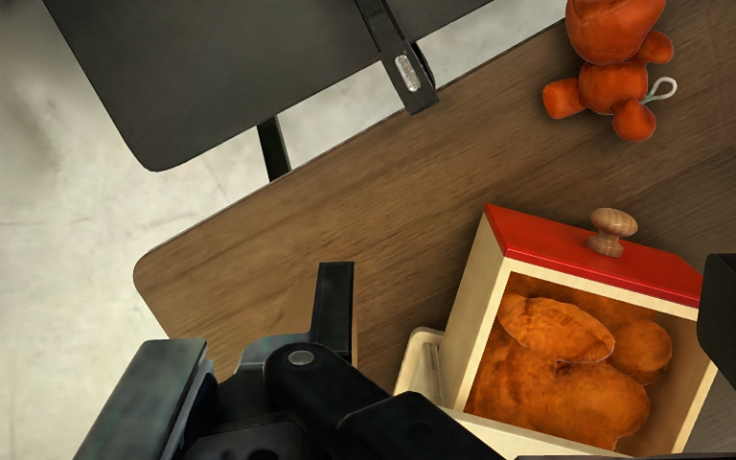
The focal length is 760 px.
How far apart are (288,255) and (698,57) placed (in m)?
0.26

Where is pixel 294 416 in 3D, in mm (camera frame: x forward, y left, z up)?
(109, 11, -27)

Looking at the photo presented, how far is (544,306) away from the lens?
1.258 ft

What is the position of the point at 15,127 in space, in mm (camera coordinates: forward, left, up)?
(1175, 544, 158)

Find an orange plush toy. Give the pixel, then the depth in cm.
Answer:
(600, 23), 37.3 cm

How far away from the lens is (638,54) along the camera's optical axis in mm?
386

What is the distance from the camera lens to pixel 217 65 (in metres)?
0.42

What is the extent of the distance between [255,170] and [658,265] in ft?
2.79

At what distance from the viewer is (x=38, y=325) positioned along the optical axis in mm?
1254

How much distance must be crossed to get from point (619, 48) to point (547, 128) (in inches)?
2.57

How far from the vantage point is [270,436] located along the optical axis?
0.375 ft

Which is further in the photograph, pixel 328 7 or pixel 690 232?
pixel 690 232

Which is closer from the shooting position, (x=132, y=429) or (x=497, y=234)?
(x=132, y=429)

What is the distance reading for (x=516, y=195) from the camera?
43.9cm

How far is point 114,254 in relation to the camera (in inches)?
47.91

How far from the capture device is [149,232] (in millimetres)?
1205

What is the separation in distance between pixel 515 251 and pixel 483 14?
2.702 feet
